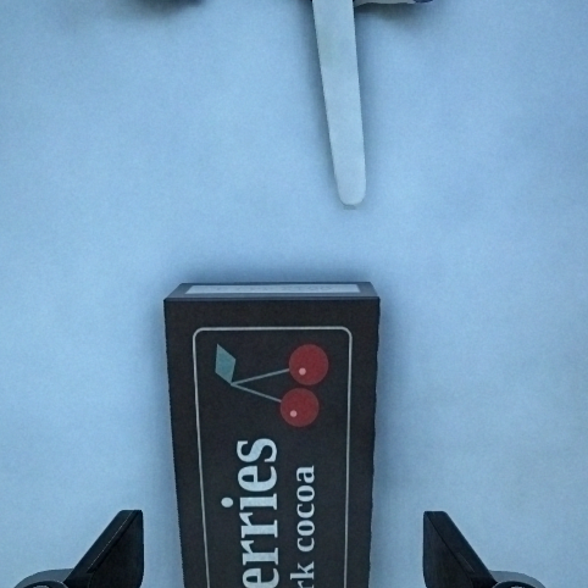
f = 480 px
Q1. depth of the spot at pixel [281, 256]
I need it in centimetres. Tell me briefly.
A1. Looks like 15.4 centimeters.

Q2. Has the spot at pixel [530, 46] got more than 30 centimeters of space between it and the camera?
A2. no

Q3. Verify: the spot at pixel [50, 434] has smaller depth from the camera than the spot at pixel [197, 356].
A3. no

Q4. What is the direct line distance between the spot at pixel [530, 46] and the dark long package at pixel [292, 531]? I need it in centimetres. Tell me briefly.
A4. Around 16.7 centimeters, point to point.

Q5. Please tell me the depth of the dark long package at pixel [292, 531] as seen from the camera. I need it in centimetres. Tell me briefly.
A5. I'd say 15.9 centimeters.

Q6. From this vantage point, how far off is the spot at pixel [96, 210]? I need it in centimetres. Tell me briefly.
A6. Depth: 15.0 centimeters.

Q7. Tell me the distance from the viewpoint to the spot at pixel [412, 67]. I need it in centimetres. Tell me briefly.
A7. Looks like 14.0 centimeters.

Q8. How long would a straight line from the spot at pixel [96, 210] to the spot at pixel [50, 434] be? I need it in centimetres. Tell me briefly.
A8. 8.2 centimeters or so.

